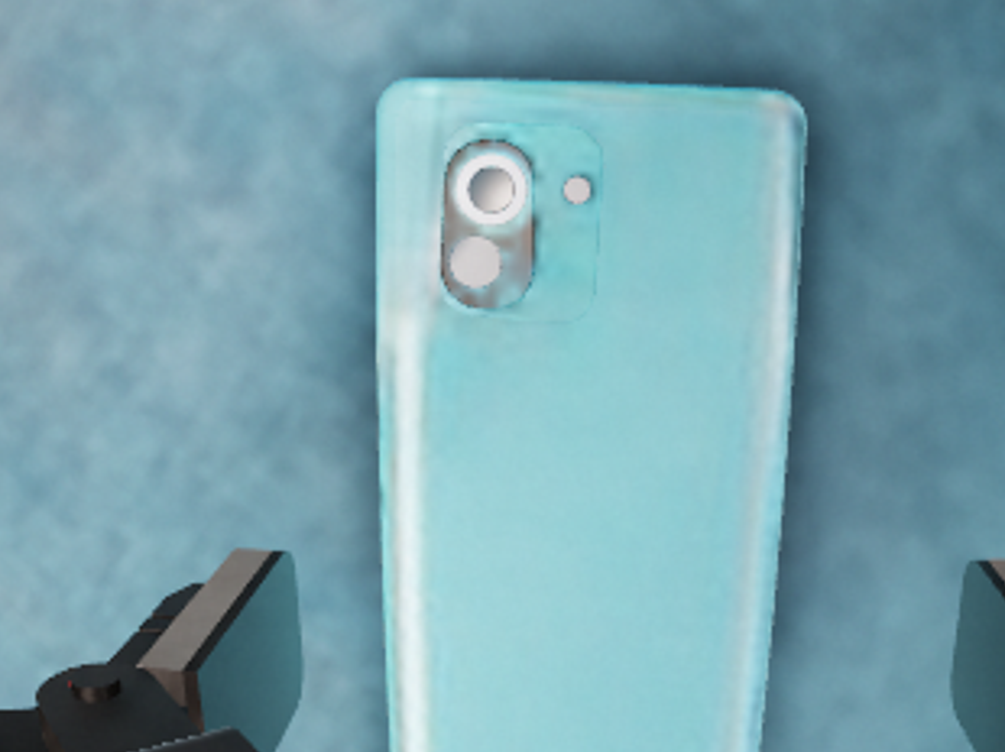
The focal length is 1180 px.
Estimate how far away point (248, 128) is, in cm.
21.1
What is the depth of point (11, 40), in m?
0.21
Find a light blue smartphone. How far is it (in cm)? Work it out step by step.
Location: (646, 487)
Edge pixels: (380, 468), (783, 468)
Span in the image = 783 - 380 = 403 px
Real span ≈ 7.3 cm
Distance from the camera = focal length · real span / span in the image = 1180 · 7.3 / 403 = 21.4 cm
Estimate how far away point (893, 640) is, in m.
0.22
